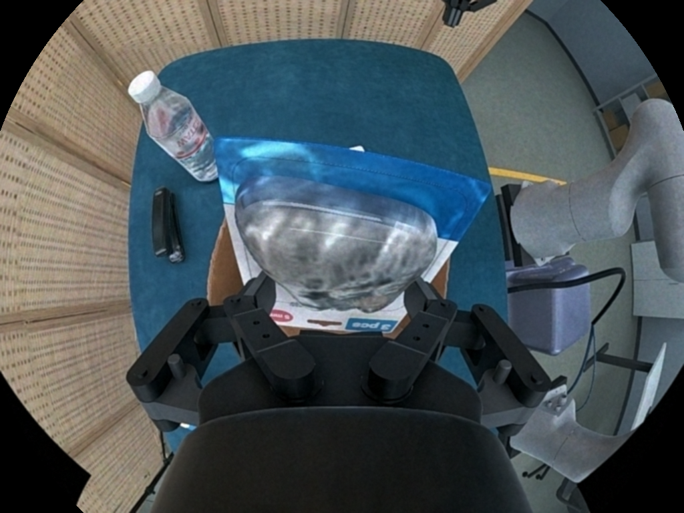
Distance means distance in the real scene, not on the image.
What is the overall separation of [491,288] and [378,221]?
0.43 metres

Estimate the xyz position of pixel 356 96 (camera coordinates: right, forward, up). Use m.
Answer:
(0.027, 0.412, 0.306)

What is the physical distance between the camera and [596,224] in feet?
0.79

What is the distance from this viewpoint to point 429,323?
84 millimetres

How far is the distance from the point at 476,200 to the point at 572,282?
0.42 metres

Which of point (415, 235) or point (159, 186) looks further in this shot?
point (159, 186)

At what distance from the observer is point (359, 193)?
0.339 feet

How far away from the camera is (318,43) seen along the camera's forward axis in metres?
0.41

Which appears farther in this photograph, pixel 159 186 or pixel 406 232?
pixel 159 186

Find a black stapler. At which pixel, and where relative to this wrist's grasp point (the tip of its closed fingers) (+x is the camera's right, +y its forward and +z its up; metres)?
(161, 216), offset (-0.267, 0.146, 0.077)

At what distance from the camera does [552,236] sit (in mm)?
339

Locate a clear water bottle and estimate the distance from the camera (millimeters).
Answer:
(182, 141), 231 millimeters

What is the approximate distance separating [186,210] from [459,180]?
40.7 cm

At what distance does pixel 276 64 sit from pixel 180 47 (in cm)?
74.0

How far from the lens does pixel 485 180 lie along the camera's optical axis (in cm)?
43.7

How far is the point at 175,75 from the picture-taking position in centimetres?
36.6

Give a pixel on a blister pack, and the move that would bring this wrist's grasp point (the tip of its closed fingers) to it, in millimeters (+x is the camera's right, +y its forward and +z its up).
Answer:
(352, 274), offset (6, -42, 9)

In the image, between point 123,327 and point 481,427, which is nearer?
point 481,427

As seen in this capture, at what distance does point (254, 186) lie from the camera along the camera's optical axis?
9.6 centimetres

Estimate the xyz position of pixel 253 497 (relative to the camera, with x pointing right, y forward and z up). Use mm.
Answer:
(-9, 16, -25)
